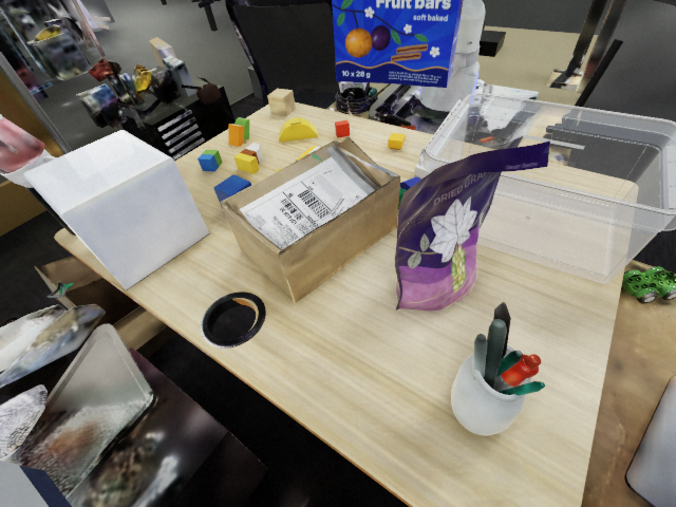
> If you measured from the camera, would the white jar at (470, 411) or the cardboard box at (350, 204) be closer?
The white jar is nearer.
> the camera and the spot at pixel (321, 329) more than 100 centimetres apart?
nope
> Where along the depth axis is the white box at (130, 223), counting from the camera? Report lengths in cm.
I'd estimate 51.3 centimetres.
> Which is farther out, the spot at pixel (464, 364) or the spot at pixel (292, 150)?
The spot at pixel (292, 150).
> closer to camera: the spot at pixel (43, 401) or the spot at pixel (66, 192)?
The spot at pixel (66, 192) is closer.
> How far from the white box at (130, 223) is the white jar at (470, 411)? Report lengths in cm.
Roughly 51.6 centimetres in a straight line.
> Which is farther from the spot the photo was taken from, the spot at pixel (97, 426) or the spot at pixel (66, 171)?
The spot at pixel (97, 426) is the more distant one.
